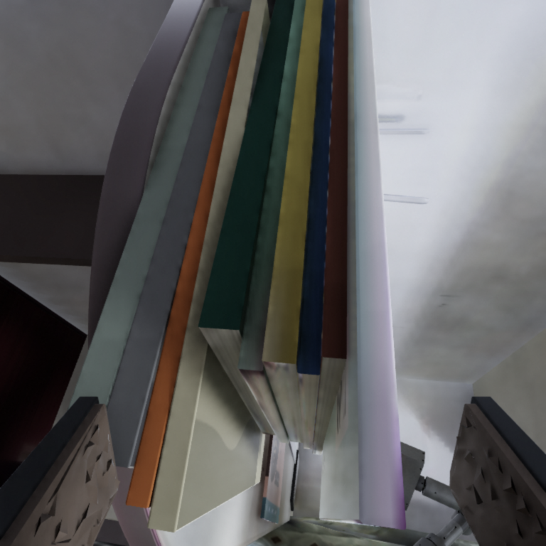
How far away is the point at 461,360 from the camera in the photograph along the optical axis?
1.082 metres

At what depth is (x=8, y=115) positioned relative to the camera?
497 mm

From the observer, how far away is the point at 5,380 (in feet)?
3.262

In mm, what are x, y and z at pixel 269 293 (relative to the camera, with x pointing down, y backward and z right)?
(7, -133, -1)

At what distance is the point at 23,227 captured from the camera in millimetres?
524

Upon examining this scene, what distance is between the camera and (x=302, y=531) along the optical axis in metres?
0.988

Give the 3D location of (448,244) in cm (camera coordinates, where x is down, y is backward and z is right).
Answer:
(-4.6, -62.5, 28.8)

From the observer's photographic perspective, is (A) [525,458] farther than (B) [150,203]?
No

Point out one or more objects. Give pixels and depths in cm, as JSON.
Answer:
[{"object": "salmon pink workbook", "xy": [266, 511], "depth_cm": 56.2}, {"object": "grey book", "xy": [150, 345], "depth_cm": 13.9}, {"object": "dark green textbook", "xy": [242, 220], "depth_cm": 14.7}]

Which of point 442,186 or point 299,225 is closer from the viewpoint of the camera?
point 299,225

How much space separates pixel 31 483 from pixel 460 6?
427mm

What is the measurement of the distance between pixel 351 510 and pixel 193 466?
0.071 metres

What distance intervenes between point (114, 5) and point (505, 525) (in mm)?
462

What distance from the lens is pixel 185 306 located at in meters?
0.147

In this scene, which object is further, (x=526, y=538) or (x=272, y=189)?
(x=272, y=189)

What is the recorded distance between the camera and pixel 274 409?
17.2cm

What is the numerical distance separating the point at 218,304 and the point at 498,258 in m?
0.650

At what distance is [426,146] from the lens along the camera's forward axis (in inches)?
18.15
